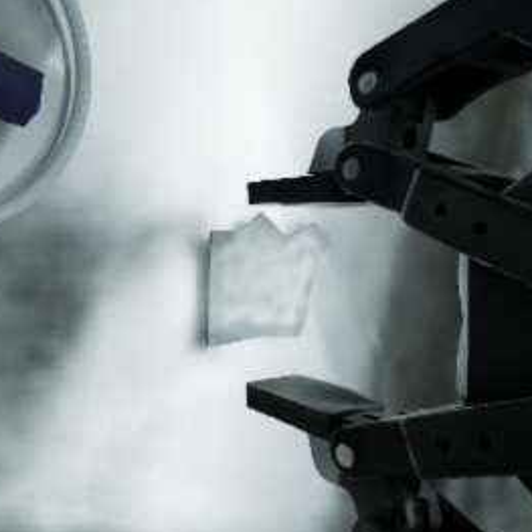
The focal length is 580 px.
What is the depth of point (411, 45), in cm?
12.2
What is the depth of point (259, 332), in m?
0.202
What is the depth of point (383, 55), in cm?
12.9
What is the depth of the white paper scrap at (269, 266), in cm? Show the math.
Physical size ≈ 4.2 cm
Edges: (268, 337), (270, 218)
Size in the image = √((270 - 268)² + (337 - 218)²) = 119 px
Depth = focal length · physical size / size in the image = 580 · 4.2 / 119 = 20.5 cm
